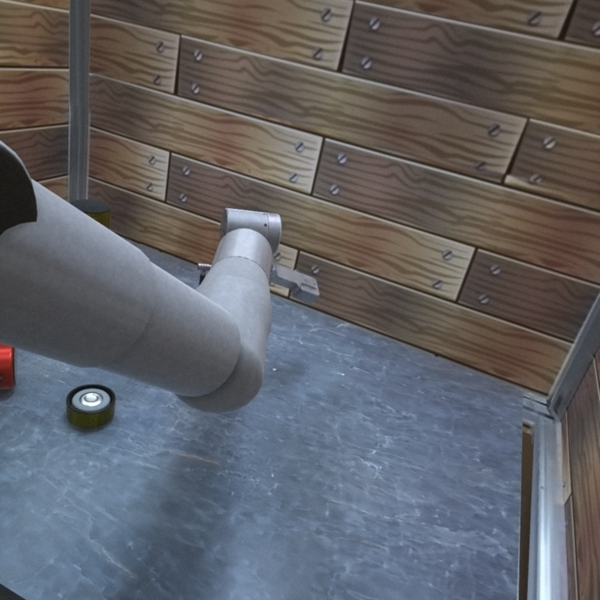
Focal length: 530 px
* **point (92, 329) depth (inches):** 12.1
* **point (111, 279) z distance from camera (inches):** 12.1
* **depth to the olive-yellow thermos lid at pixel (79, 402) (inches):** 29.1
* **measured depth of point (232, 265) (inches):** 23.1
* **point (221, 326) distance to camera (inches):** 16.7
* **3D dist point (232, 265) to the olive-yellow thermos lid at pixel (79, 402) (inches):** 13.1
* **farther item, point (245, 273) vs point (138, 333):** point (245, 273)
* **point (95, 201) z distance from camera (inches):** 35.7
